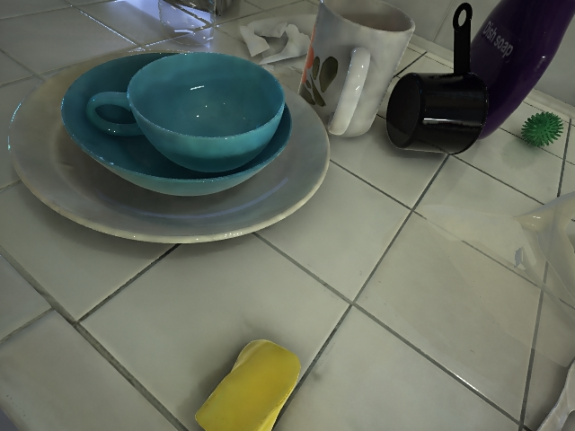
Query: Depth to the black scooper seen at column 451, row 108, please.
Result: about 0.292 m
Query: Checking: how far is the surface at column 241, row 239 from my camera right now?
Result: about 0.234 m
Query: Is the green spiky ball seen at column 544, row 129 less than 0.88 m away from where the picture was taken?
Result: yes
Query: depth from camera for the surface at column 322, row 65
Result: about 0.293 m
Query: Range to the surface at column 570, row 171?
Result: about 0.382 m
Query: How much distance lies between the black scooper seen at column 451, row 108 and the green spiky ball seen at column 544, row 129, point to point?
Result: about 0.171 m
